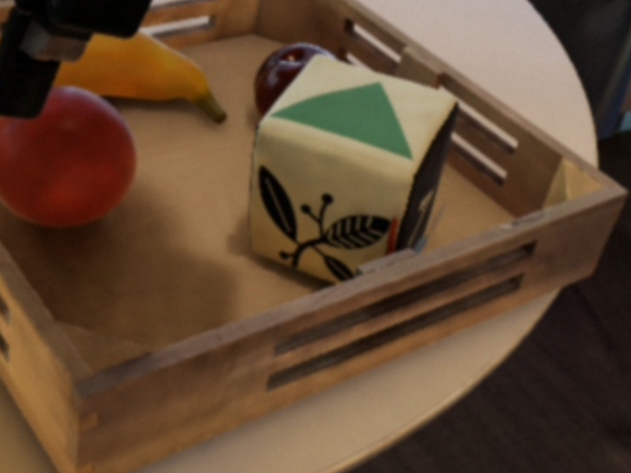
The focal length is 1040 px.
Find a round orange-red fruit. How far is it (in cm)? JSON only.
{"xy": [97, 162], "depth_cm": 46.9}
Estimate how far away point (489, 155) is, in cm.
56.9
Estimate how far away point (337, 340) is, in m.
0.434
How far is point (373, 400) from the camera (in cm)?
45.1
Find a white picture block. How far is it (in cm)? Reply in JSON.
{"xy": [333, 119], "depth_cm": 46.8}
